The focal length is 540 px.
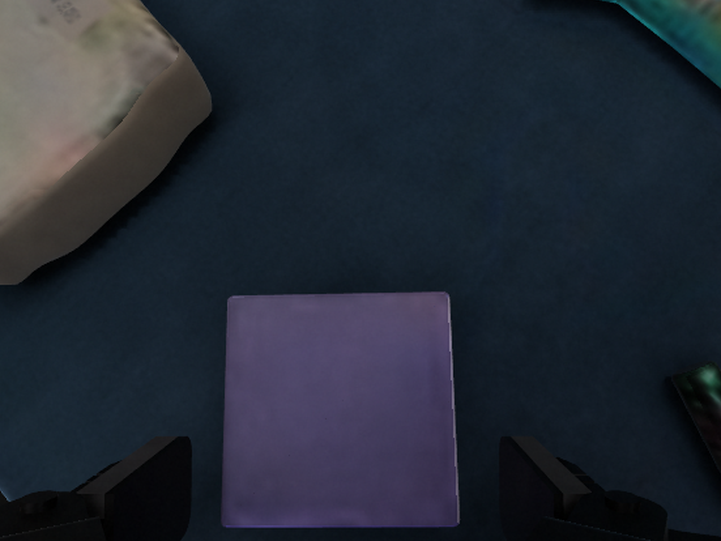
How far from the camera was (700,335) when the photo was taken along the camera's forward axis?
0.556 feet

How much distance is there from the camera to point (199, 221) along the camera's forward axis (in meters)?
0.18

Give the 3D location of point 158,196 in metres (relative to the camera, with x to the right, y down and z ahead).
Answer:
(-0.069, -0.025, 0.185)

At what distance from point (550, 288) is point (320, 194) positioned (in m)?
0.08

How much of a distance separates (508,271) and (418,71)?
0.08 metres

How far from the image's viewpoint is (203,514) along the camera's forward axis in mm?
162

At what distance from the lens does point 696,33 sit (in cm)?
18.1

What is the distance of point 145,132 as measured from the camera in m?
0.16

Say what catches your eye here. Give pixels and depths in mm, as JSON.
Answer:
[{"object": "purple box", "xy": [301, 421], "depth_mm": 118}]

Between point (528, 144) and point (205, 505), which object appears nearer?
point (205, 505)

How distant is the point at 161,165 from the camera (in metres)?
0.18

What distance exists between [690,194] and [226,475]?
0.556 feet

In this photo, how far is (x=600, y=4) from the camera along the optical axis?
19.8 cm

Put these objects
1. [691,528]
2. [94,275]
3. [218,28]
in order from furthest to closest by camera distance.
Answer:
[218,28] → [94,275] → [691,528]

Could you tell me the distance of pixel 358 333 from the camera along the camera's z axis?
12.2cm

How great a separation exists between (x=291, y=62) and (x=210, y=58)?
3.0 cm

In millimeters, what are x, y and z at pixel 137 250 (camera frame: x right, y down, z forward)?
(-74, -7, 181)

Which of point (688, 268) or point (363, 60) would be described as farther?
point (363, 60)
